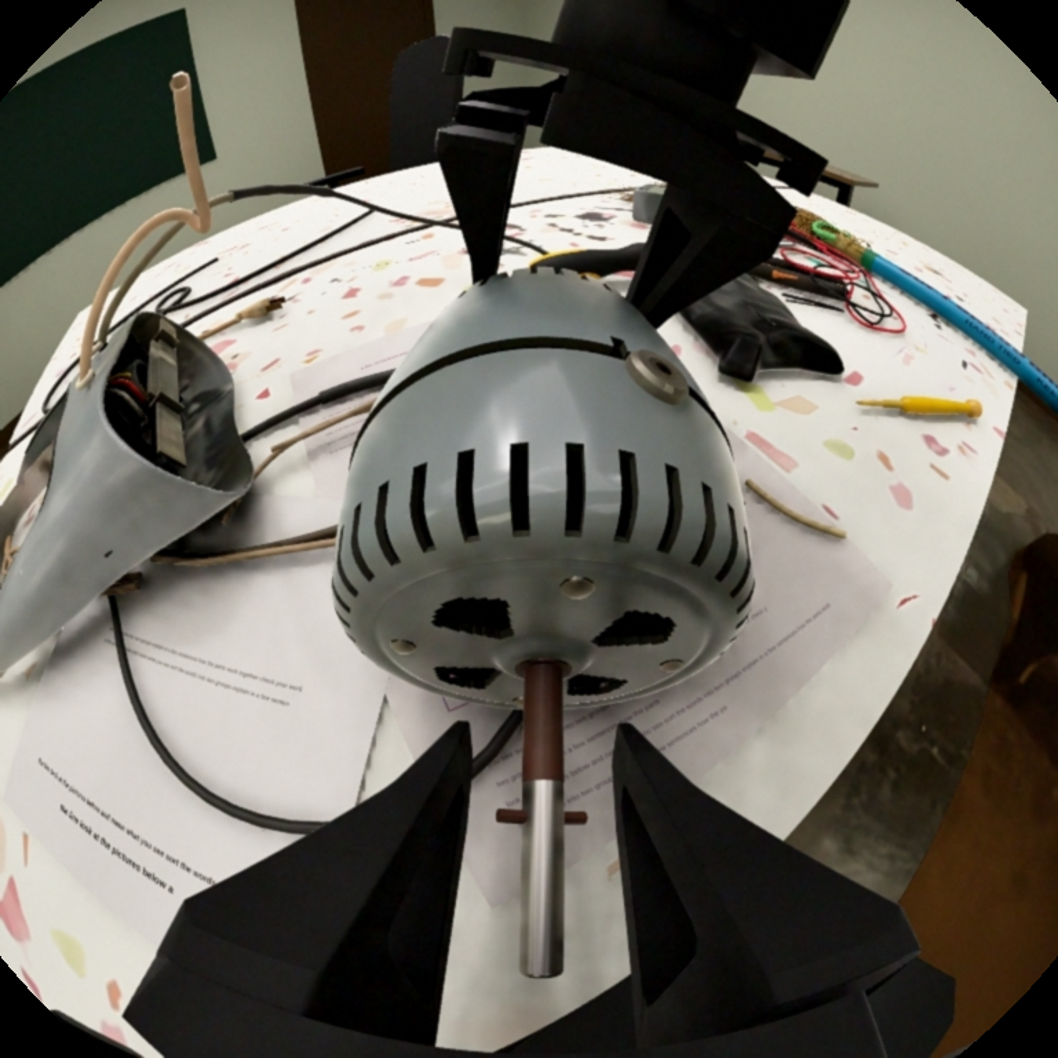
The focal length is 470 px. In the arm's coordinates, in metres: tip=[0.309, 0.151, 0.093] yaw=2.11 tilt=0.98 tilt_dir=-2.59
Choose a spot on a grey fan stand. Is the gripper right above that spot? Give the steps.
Grey fan stand: at (105, 469)
Spot straight below the gripper: (544, 764)
Error right in the image ≈ -0.162 m
Error up in the image ≈ 0.068 m
Image right, in the arm's axes = (cos(yaw), sin(yaw)) = (cos(2.11), sin(2.11)) = (-0.513, 0.858)
Image up, in the arm's axes = (-sin(yaw), cos(yaw)) = (-0.858, -0.513)
Move = error right × image right + error up × image up = -0.162 × (-0.513, 0.858) + 0.068 × (-0.858, -0.513) = (0.025, -0.174) m
New position = tip + move = (0.309, 0.151) + (0.025, -0.174) = (0.334, -0.023) m
Distance to move = √(0.025² + (-0.174)²) = 0.176 m
Lined up (within 0.02 m)? 0.176 ≥ 0.02, so no
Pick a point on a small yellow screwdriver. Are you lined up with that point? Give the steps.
Small yellow screwdriver: at (941, 408)
Spot straight below the gripper: (544, 764)
Error right in the image ≈ 0.269 m
Error up in the image ≈ 0.182 m
Image right, in the arm's axes = (cos(yaw), sin(yaw)) = (cos(2.11), sin(2.11)) = (-0.513, 0.858)
Image up, in the arm's axes = (-sin(yaw), cos(yaw)) = (-0.858, -0.513)
Move = error right × image right + error up × image up = 0.269 × (-0.513, 0.858) + 0.182 × (-0.858, -0.513) = (-0.294, 0.137) m
New position = tip + move = (0.309, 0.151) + (-0.294, 0.137) = (0.015, 0.288) m
Distance to move = √((-0.294)² + 0.137²) = 0.324 m
Lined up (within 0.02 m)? 0.324 ≥ 0.02, so no
